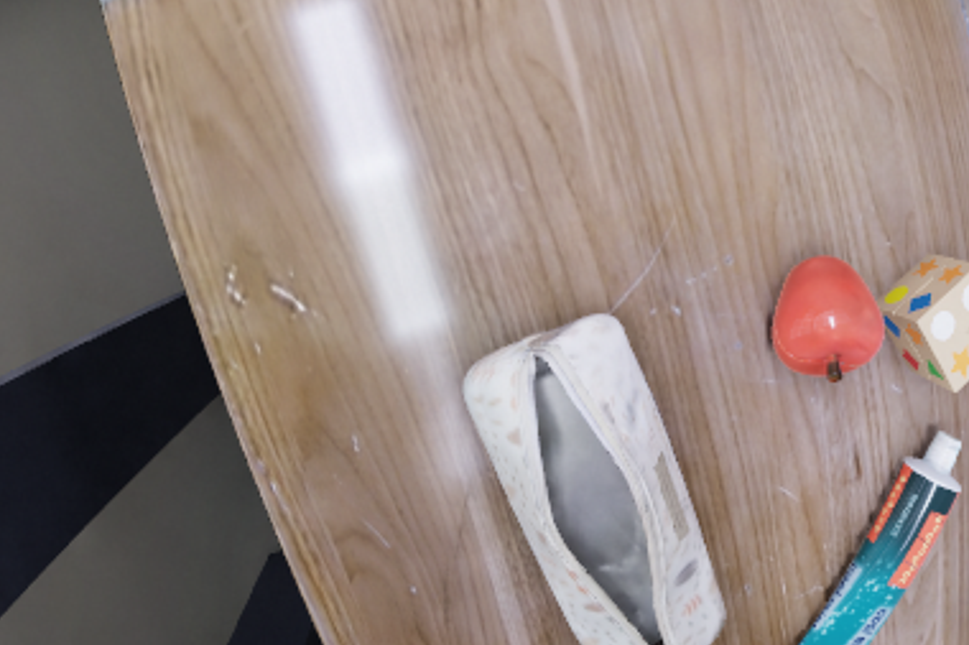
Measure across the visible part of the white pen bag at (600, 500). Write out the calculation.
True size: about 8.9 cm
Edge pixels: (525, 535), (678, 466)
Size in pixels = sqrt((678 - 525)^2 + (535 - 466)^2) = 168 px
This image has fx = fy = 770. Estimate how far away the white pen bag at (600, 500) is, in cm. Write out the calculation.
Distance from the camera = focal length * true size / size in pixels = 770 * 8.9 / 168 = 40.8 cm
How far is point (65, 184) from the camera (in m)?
1.163
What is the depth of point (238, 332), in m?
0.382
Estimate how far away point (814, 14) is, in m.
0.330
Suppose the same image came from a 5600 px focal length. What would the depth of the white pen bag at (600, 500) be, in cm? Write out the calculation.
Distance from the camera = focal length * true size / size in pixels = 5600 * 8.9 / 168 = 296.7 cm
